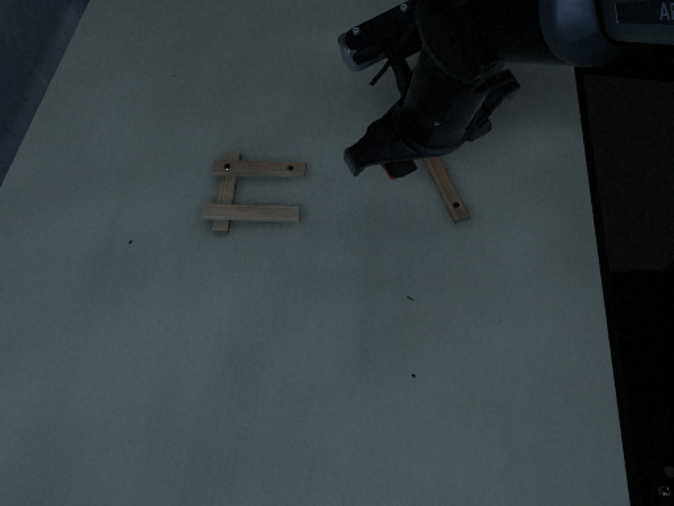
* **the plain pale wooden stick at x=282, y=214 depth value:** 624 mm
* **the spot at x=150, y=74 behind the spot at x=69, y=453 (depth):** 242 mm
* **viewer distance to the spot at x=585, y=421:** 494 mm
